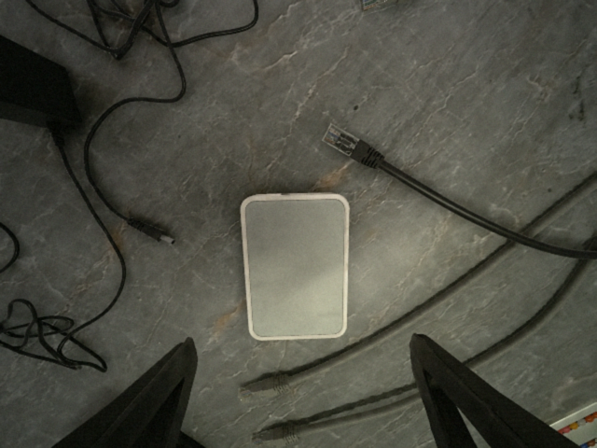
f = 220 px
depth of the black network cable at 340,140
Give it in centimetres. Answer: 14 cm from the camera.
Give the depth of the surface at 93,251 relative to the camera. Give it in centimetres. Answer: Around 17 cm.
How far does the camera sit from the black power adapter at 26,83, in centimetres? Answer: About 12 cm from the camera.
Along the optical axis, what's the offset from the surface at 267,309 to the grey network cable at 261,441, in centimetres? Answer: About 4 cm.
Which is the closer of the two, the white box at 301,277 or the surface at 143,353? Answer: I'd say the white box at 301,277.
Can you tell how far the surface at 473,184 is from the camera, in centimetres? Answer: Around 16 cm.
